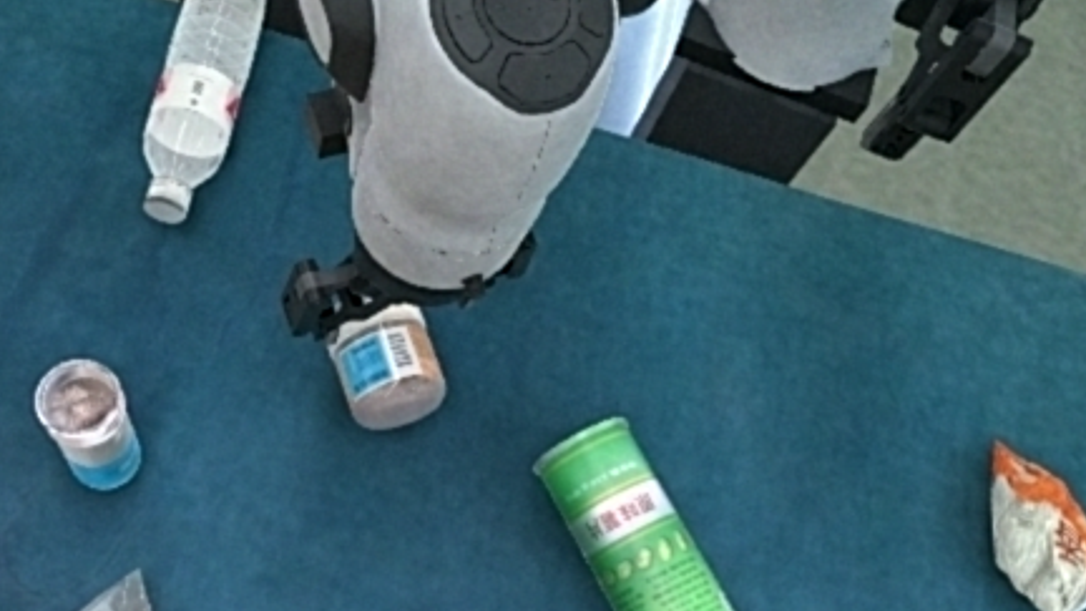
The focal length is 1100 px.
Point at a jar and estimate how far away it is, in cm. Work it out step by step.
Pixel: (408, 375)
Opposite edges: (373, 324), (407, 424)
Size in pixels = √((407 - 373)² + (424 - 324)²) = 106 px
True size ≈ 7.7 cm
Distance from the camera = focal length · true size / size in pixels = 1100 · 7.7 / 106 = 79.9 cm
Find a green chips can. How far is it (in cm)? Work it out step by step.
Pixel: (654, 561)
Opposite edges: (608, 599), (698, 551)
Size in pixels = √((698 - 608)² + (599 - 551)²) = 102 px
True size ≈ 6.6 cm
Distance from the camera = focal length · true size / size in pixels = 1100 · 6.6 / 102 = 71.2 cm
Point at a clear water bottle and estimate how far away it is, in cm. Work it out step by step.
Pixel: (184, 137)
Opposite edges: (166, 62), (243, 85)
Size in pixels = √((243 - 166)² + (85 - 62)²) = 80 px
True size ≈ 6.1 cm
Distance from the camera = focal length · true size / size in pixels = 1100 · 6.1 / 80 = 83.9 cm
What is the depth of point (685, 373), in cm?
84.5
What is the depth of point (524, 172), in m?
0.422
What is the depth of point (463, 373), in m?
0.824
